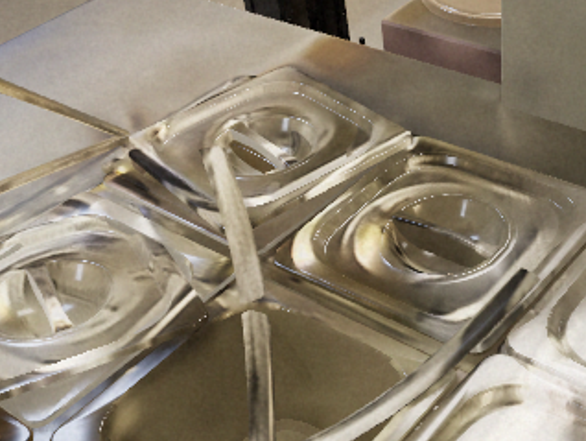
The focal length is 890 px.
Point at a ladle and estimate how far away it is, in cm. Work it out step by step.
Position in the image: (246, 253)
Endpoints: (214, 148), (255, 300)
Size in pixels = sqrt((255 - 214)^2 + (300 - 148)^2) = 157 px
True size ≈ 9.9 cm
Depth = focal length * true size / size in pixels = 890 * 9.9 / 157 = 56.1 cm
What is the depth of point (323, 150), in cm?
62.5
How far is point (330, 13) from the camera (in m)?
1.47
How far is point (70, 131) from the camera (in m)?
0.69
